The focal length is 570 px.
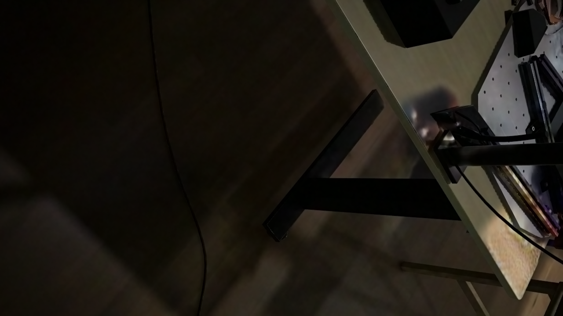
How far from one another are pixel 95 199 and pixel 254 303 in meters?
0.609

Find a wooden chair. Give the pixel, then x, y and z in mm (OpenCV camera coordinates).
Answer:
[464, 279], at (642, 427, 1988)

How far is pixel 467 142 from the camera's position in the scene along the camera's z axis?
992mm

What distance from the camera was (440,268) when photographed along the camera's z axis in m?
2.063

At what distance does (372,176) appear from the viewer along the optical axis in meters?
2.111

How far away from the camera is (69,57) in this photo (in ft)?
4.711

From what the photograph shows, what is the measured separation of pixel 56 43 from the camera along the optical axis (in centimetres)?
141.7

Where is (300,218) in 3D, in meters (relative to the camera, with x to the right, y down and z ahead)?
(0.062, 0.202, 1.890)

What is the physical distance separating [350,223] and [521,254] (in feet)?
3.034

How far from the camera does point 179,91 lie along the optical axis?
1625 mm

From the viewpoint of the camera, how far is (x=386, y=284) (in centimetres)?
214.4

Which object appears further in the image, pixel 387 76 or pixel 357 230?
pixel 357 230

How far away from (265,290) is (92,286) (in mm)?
560

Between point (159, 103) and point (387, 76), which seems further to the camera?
point (159, 103)

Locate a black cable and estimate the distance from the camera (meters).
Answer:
(504, 140), 0.934 meters

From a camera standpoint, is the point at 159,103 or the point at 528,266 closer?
the point at 528,266

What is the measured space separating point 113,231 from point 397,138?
3.857 ft

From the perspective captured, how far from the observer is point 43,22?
139.9 centimetres

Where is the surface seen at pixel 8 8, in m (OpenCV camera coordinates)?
(-0.652, -0.358, 1.350)
